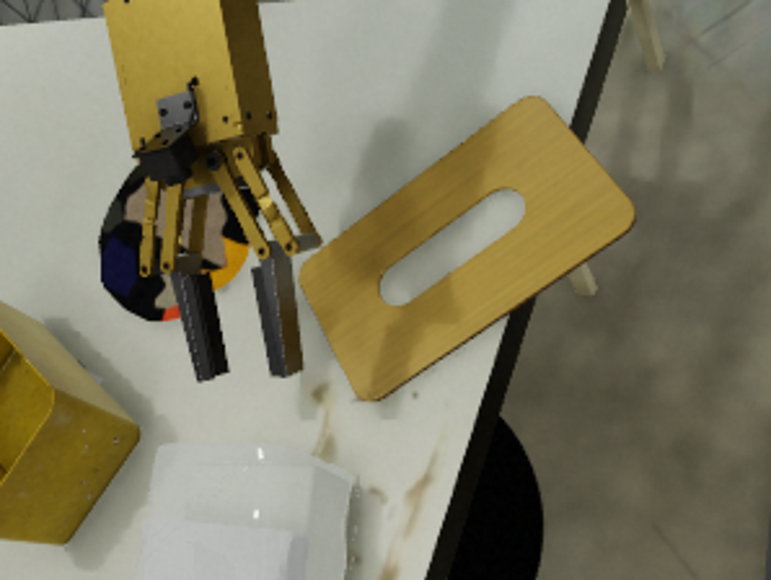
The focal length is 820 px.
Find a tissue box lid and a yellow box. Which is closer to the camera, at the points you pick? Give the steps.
Tissue box lid: at (570, 216), depth ≈ 51.1 cm
Yellow box: at (55, 425), depth ≈ 57.9 cm
Comparison: 51.1 < 57.9
Closer to the camera: tissue box lid
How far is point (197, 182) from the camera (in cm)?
49.3
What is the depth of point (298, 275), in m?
0.61
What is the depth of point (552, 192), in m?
0.52
